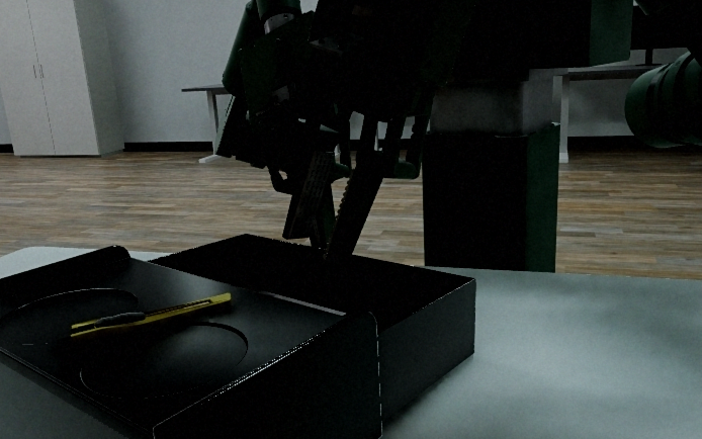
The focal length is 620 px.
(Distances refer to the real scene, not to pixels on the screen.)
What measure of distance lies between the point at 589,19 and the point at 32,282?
57.4 centimetres

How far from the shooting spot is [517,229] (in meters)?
0.77

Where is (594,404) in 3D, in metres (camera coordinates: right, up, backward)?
(0.149, -0.113, -0.379)

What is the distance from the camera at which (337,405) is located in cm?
31.9

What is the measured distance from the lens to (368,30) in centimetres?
38.1

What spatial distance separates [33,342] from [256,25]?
47.8 centimetres

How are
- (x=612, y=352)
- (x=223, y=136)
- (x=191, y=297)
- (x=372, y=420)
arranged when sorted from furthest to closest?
(x=223, y=136), (x=612, y=352), (x=191, y=297), (x=372, y=420)

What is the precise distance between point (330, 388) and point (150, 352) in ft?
0.32

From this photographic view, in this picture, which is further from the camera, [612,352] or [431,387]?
[612,352]

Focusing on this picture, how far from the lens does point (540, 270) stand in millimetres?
834

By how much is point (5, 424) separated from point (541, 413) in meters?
0.31

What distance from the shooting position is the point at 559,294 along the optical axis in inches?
21.45

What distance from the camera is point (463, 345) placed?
0.43 metres

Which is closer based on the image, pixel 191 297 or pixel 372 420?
pixel 372 420

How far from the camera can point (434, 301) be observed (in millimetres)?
393

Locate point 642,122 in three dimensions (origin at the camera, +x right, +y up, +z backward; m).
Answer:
(0.242, 0.080, -0.513)

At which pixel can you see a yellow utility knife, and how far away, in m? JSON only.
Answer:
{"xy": [83, 337], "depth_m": 0.330}

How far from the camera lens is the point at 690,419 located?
358mm
